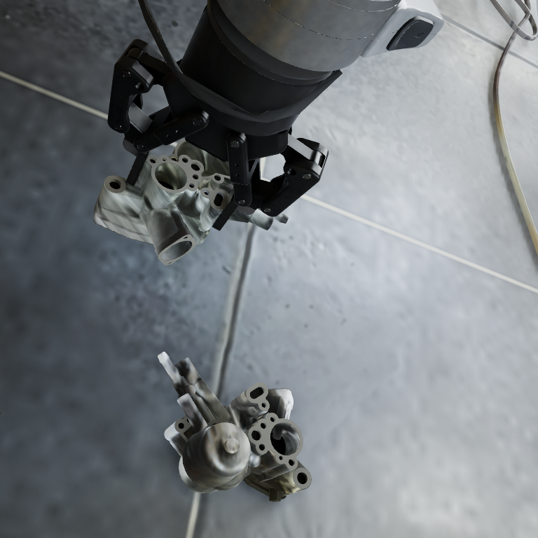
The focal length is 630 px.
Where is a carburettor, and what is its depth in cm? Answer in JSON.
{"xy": [242, 436], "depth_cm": 41.5}
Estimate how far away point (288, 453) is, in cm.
46.0
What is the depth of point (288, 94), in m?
0.333
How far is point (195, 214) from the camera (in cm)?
47.0
